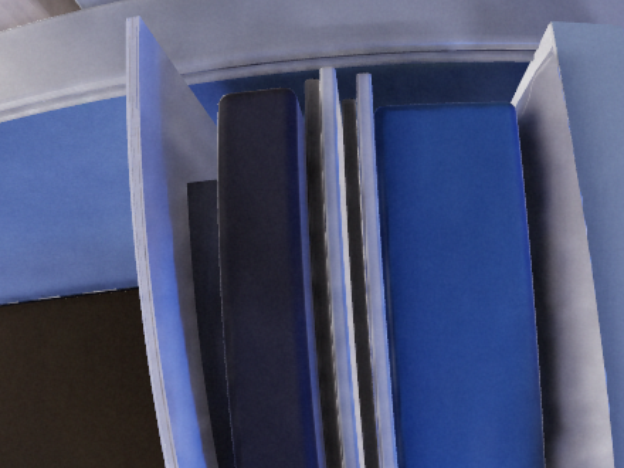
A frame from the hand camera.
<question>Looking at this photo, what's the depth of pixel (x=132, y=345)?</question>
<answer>Roughly 0.539 m</answer>
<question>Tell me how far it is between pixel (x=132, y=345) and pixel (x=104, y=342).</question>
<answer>Roughly 0.029 m</answer>
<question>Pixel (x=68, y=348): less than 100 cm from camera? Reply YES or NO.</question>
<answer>YES</answer>
